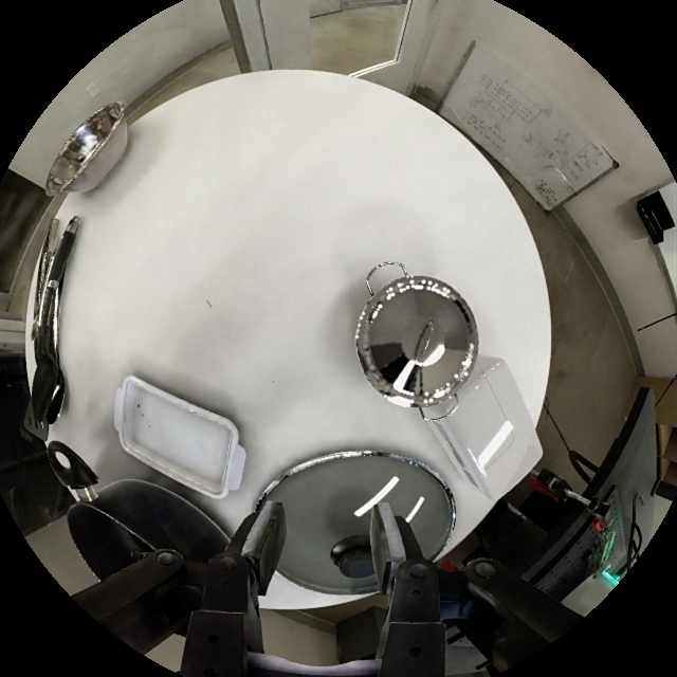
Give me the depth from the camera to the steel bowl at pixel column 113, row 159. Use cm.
22.0 centimetres
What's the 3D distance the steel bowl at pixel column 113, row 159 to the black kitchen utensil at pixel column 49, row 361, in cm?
34.1 centimetres
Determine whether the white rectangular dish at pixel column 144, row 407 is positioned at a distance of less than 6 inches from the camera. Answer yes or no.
No
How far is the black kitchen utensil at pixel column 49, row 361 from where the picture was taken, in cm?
22.2 centimetres
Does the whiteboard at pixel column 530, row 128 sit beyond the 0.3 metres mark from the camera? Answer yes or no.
Yes
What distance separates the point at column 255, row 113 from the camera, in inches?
10.1 inches
